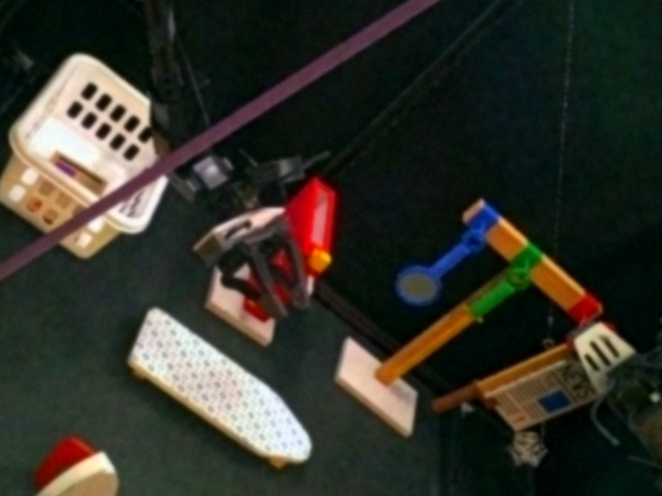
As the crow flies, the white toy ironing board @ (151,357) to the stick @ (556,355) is fifty-five centimetres.
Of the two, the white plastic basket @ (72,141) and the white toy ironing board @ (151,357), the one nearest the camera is the white toy ironing board.
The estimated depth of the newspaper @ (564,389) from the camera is one hundred thirty-nine centimetres.
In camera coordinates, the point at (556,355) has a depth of one hundred thirty-six centimetres.
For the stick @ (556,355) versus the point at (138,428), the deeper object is the stick @ (556,355).
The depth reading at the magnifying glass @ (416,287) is one hundred forty centimetres.
